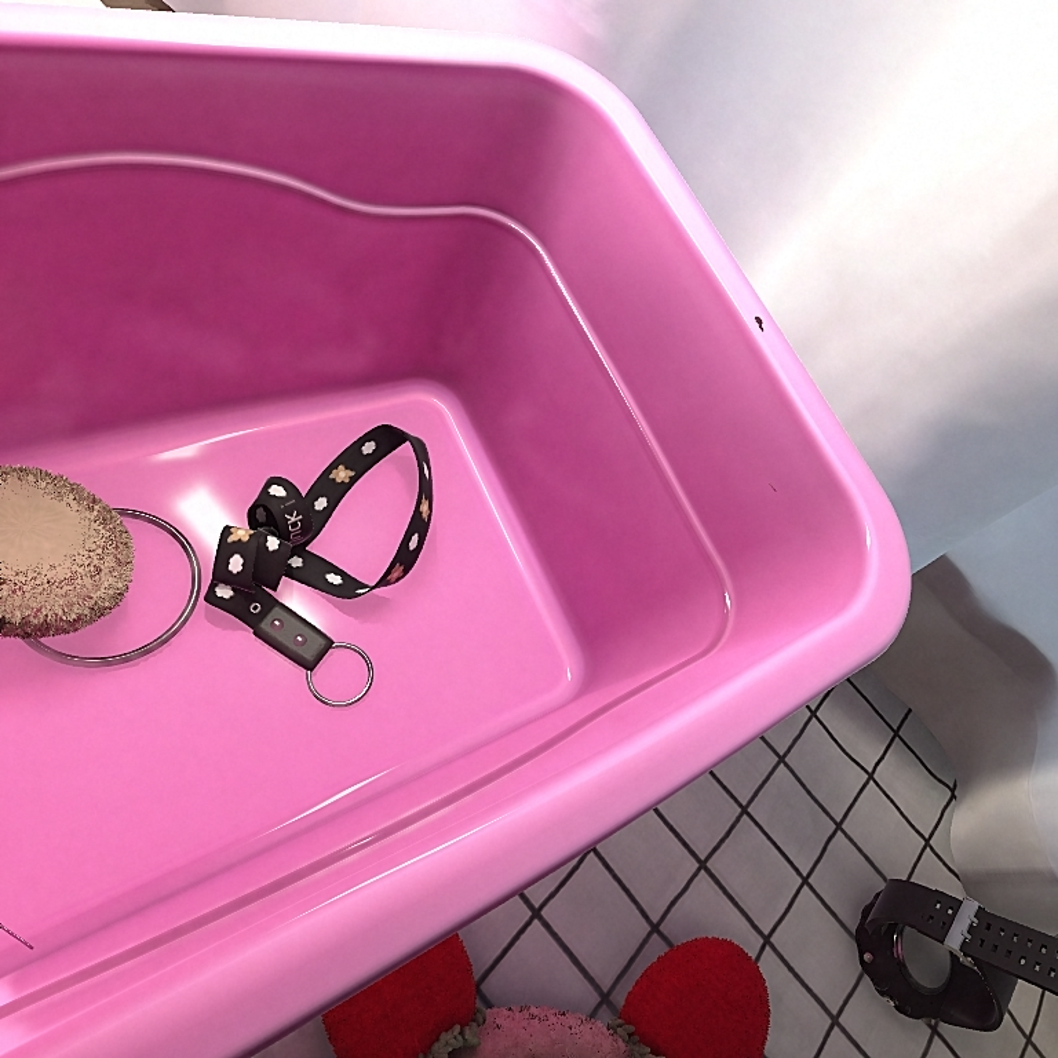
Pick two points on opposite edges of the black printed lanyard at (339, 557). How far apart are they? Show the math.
Real size ≈ 7.6 cm
Edges: (248, 523), (400, 580)
Size in the image = sqrt((400 - 248)^2 + (580 - 523)^2) = 162 px
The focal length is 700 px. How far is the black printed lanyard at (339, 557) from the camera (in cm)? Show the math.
Depth = focal length * real size / size in the image = 700 * 7.6 / 162 = 32.8 cm
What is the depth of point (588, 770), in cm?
15.5
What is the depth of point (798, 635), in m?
0.196
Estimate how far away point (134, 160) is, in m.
0.227
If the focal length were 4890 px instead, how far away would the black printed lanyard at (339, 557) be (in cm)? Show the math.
Depth = focal length * real size / size in the image = 4890 * 7.6 / 162 = 229.4 cm
